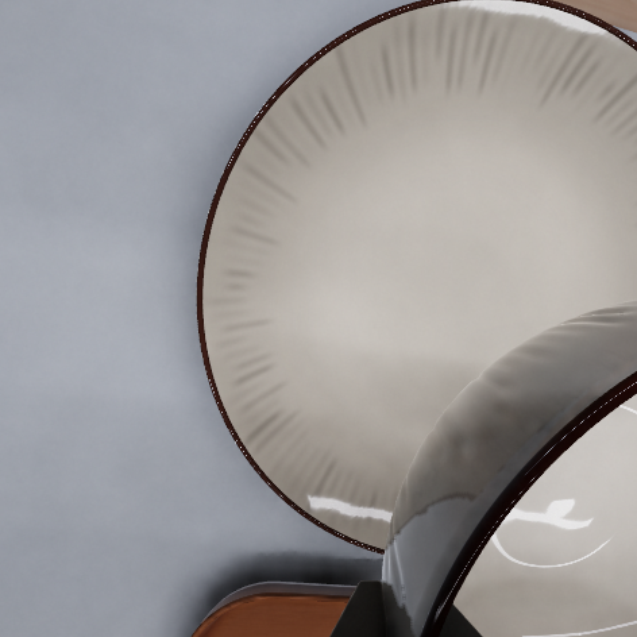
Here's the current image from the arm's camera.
which nearer the spot at pixel 308,69 or the spot at pixel 441,455 - The spot at pixel 441,455.
the spot at pixel 190,255 camera depth - 168 mm.
range to the spot at pixel 286,235 - 155 mm.
estimated depth of the spot at pixel 447,139 - 159 mm.
lens-to-spot at pixel 93,556 distance - 181 mm.
Euclidean the spot at pixel 447,139–the spot at pixel 308,69 - 53 mm.
direct distance the spot at pixel 93,556–the spot at pixel 190,255 - 120 mm.
